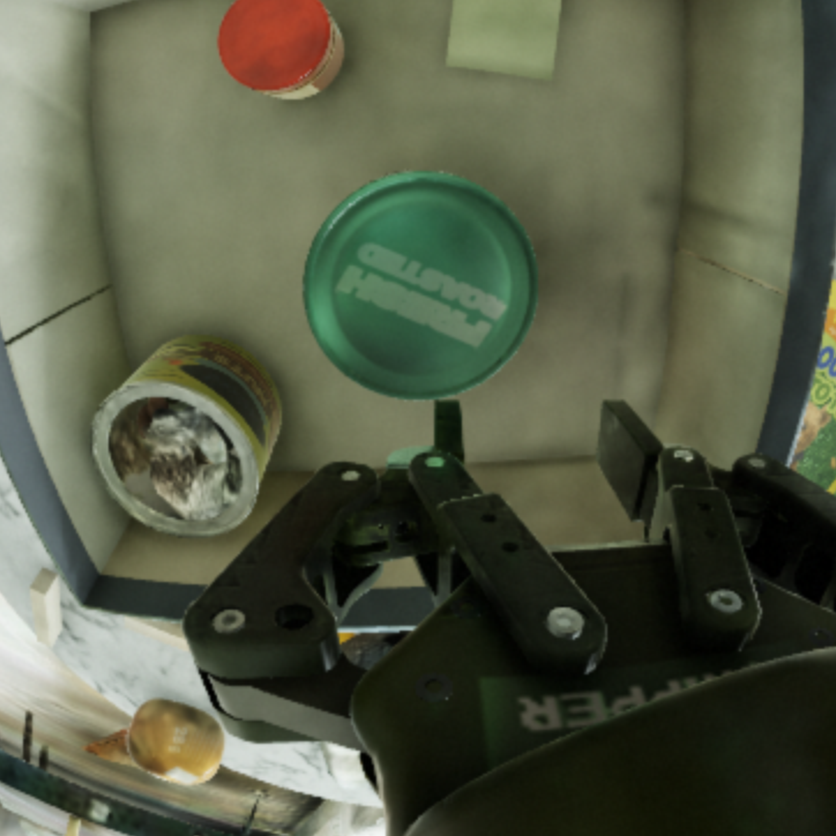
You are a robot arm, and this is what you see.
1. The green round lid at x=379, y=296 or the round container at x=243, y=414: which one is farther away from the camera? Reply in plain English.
It's the round container.
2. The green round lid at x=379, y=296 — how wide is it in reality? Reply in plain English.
It measures about 8.6 centimetres.
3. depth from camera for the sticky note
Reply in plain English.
I'd estimate 21.6 centimetres.
